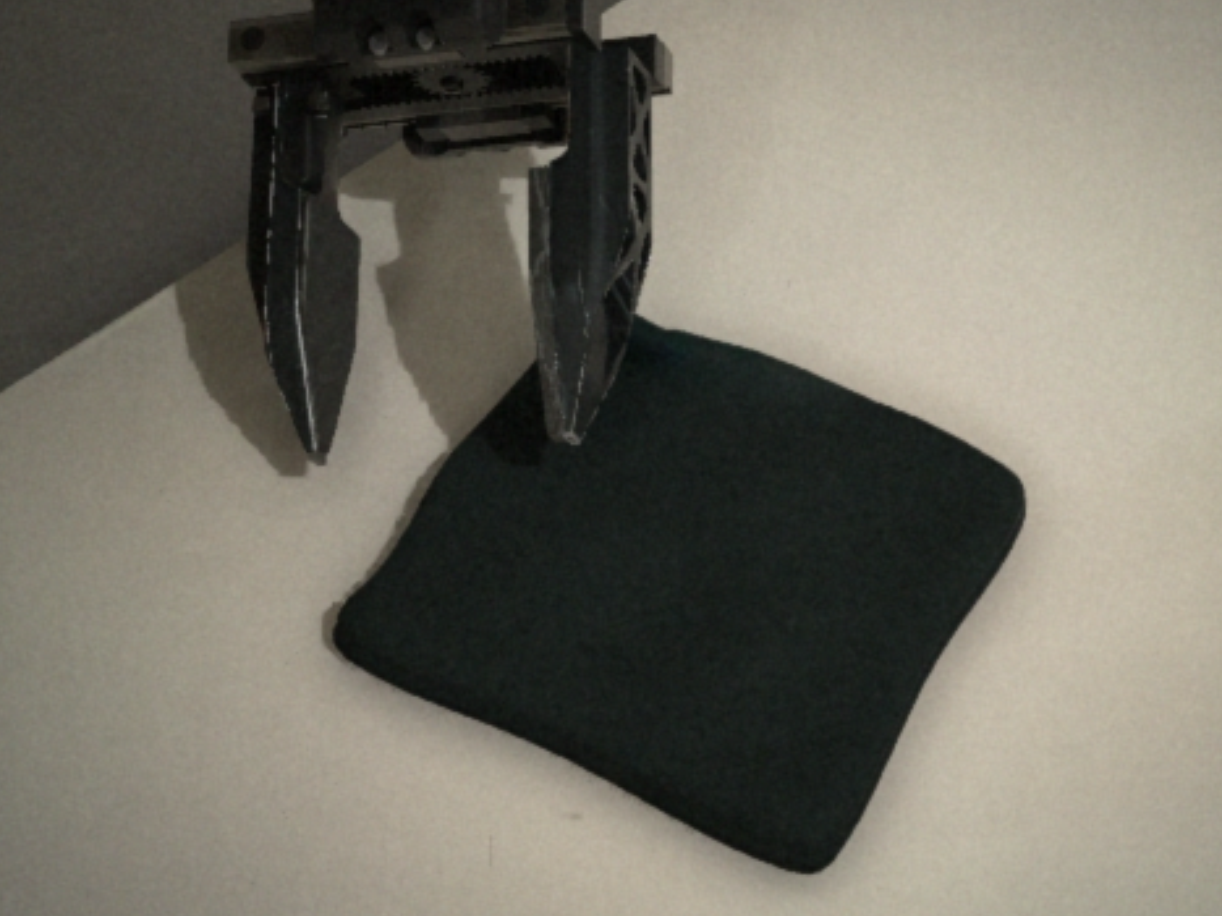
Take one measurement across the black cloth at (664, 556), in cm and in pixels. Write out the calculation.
True span: about 10.5 cm
Opposite edges: (450, 453), (925, 681)
Span in the image = sqrt((925 - 450)^2 + (681 - 453)^2) = 527 px
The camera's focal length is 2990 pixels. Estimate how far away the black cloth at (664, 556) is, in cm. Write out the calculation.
Distance = focal length * true span / span in the image = 2990 * 10.5 / 527 = 59.6 cm
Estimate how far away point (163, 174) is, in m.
1.84
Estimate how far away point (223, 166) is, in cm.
185.5
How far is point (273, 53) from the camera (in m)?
0.59
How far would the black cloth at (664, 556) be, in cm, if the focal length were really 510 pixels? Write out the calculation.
Distance = focal length * true span / span in the image = 510 * 10.5 / 527 = 10.2 cm
